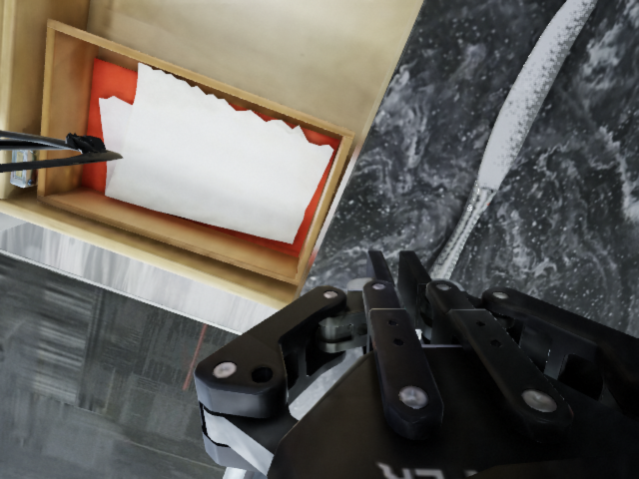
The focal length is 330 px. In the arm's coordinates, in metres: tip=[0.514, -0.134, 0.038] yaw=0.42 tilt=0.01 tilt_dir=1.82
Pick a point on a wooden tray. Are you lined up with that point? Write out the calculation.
Wooden tray: at (62, 61)
Going straight down, the gripper lands at: (376, 236)
Offset right in the picture ≈ -0.254 m
Offset up in the picture ≈ 0.121 m
Picture right, in the arm's axes = (cos(yaw), sin(yaw)) = (cos(0.42), sin(0.42)) = (0.913, 0.408)
Picture up, in the arm's axes = (-sin(yaw), cos(yaw)) = (-0.408, 0.913)
Move = offset right × picture right + offset up × picture up = -0.254 × (0.913, 0.408) + 0.121 × (-0.408, 0.913) = (-0.281, 0.007) m
New position = tip + move = (0.514, -0.134) + (-0.281, 0.007) = (0.233, -0.127) m
Distance to move = √((-0.281)² + 0.007²) = 0.281 m
Lined up (within 0.02 m)? 0.281 ≥ 0.02, so no
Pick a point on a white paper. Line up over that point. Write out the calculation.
White paper: at (196, 160)
Going straight down, the gripper lands at: (376, 236)
Offset right in the picture ≈ -0.167 m
Offset up in the picture ≈ 0.035 m
Picture right, in the arm's axes = (cos(yaw), sin(yaw)) = (cos(0.42), sin(0.42)) = (0.913, 0.408)
Picture up, in the arm's axes = (-sin(yaw), cos(yaw)) = (-0.408, 0.913)
Move = offset right × picture right + offset up × picture up = -0.167 × (0.913, 0.408) + 0.035 × (-0.408, 0.913) = (-0.167, -0.036) m
New position = tip + move = (0.514, -0.134) + (-0.167, -0.036) = (0.347, -0.170) m
Distance to move = √((-0.167)² + (-0.036)²) = 0.171 m
Already lined up (within 0.02 m)? 0.171 ≥ 0.02, so no
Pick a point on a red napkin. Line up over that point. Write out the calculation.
Red napkin: at (104, 74)
Going straight down, the gripper lands at: (376, 236)
Offset right in the picture ≈ -0.246 m
Offset up in the picture ≈ 0.115 m
Picture right, in the arm's axes = (cos(yaw), sin(yaw)) = (cos(0.42), sin(0.42)) = (0.913, 0.408)
Picture up, in the arm's axes = (-sin(yaw), cos(yaw)) = (-0.408, 0.913)
Move = offset right × picture right + offset up × picture up = -0.246 × (0.913, 0.408) + 0.115 × (-0.408, 0.913) = (-0.272, 0.005) m
New position = tip + move = (0.514, -0.134) + (-0.272, 0.005) = (0.242, -0.129) m
Distance to move = √((-0.272)² + 0.005²) = 0.272 m
Already lined up (within 0.02 m)? 0.272 ≥ 0.02, so no
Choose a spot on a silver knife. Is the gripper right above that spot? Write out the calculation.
Silver knife: at (534, 93)
Going straight down, the gripper lands at: (376, 236)
Offset right in the picture ≈ 0.082 m
Offset up in the picture ≈ 0.085 m
Picture right, in the arm's axes = (cos(yaw), sin(yaw)) = (cos(0.42), sin(0.42)) = (0.913, 0.408)
Picture up, in the arm's axes = (-sin(yaw), cos(yaw)) = (-0.408, 0.913)
Move = offset right × picture right + offset up × picture up = 0.082 × (0.913, 0.408) + 0.085 × (-0.408, 0.913) = (0.040, 0.111) m
New position = tip + move = (0.514, -0.134) + (0.040, 0.111) = (0.554, -0.023) m
Distance to move = √(0.040² + 0.111²) = 0.118 m
Lined up (within 0.02 m)? 0.118 ≥ 0.02, so no
